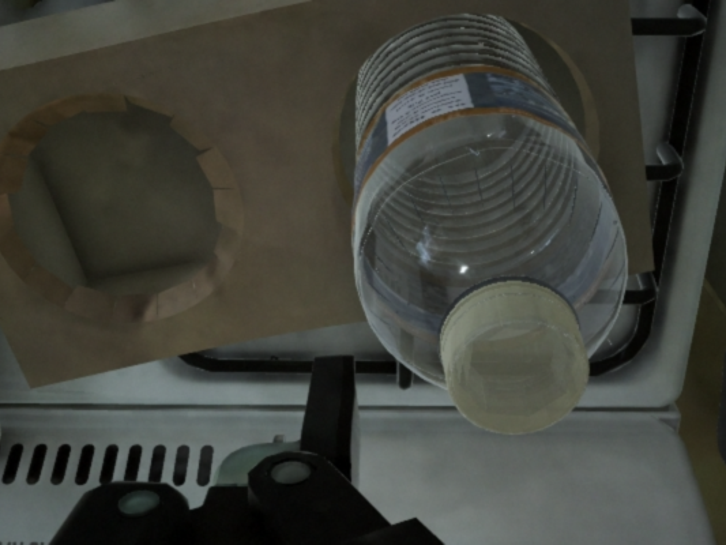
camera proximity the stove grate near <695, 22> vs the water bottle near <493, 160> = The water bottle.
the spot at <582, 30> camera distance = 264 millimeters.
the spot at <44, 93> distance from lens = 273 millimeters.
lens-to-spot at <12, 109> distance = 276 millimeters.
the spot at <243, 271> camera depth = 307 millimeters.
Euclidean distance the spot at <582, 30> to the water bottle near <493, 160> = 92 millimeters.
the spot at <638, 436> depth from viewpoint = 431 millimeters.
